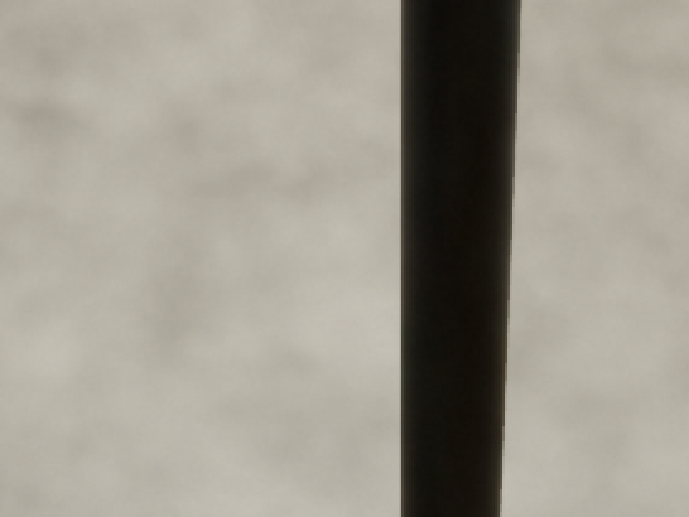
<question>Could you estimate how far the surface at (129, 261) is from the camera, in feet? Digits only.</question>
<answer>7.1</answer>
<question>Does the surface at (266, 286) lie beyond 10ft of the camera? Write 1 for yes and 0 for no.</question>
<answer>0</answer>
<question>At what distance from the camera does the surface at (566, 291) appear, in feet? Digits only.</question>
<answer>7.0</answer>
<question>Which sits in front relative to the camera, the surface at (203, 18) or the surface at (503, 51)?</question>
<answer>surface at (503, 51)</answer>
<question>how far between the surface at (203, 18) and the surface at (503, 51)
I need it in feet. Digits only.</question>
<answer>4.6</answer>
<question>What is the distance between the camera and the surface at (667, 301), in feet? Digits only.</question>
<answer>7.0</answer>
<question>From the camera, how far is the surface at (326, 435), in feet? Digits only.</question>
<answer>6.9</answer>
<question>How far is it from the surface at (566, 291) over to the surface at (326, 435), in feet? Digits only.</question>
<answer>0.5</answer>
